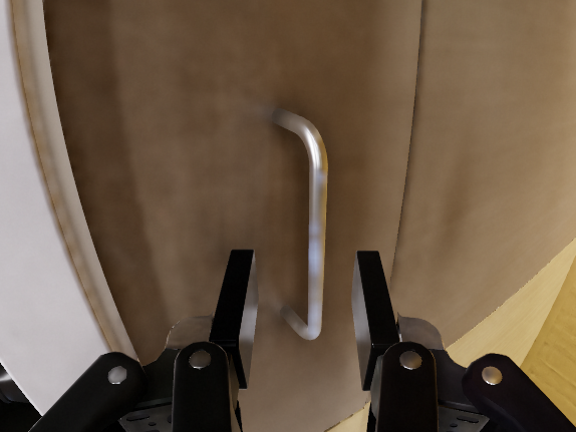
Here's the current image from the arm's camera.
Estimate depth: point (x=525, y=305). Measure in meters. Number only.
0.498
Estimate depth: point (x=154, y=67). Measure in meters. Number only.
0.112
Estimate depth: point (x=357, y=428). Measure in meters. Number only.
0.332
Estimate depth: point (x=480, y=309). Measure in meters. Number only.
0.370
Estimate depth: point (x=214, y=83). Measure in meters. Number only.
0.125
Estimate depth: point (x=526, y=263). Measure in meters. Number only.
0.401
